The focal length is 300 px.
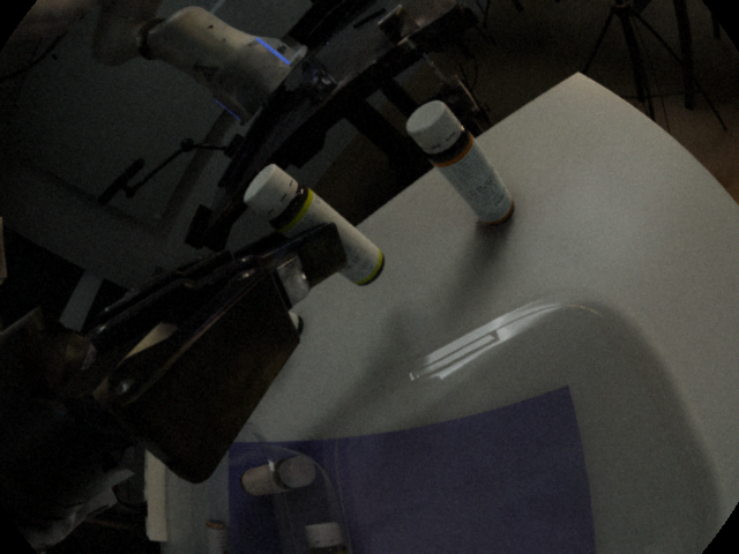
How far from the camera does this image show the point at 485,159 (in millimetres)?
127

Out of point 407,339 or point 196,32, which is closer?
point 407,339

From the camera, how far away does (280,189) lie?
11.2cm

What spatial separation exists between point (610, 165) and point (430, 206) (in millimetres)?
124

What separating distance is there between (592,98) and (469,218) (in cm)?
12.7

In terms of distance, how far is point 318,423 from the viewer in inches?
7.74

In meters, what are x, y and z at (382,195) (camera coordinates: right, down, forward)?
(0.071, -0.438, 1.563)

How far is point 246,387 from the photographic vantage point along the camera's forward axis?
0.067 meters

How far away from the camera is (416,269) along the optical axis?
0.626 feet

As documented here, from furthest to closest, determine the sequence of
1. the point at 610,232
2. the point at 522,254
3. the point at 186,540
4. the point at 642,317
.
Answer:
the point at 186,540
the point at 522,254
the point at 610,232
the point at 642,317

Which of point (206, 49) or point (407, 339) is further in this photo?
point (206, 49)

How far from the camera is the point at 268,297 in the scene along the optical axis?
0.080 m

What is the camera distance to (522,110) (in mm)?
174

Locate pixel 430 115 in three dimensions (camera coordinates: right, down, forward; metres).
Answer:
(0.025, -0.067, 0.110)

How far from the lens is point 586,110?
5.36 inches

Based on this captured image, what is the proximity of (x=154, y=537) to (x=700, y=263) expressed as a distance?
2.686ft

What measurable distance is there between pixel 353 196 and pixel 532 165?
1.676 meters
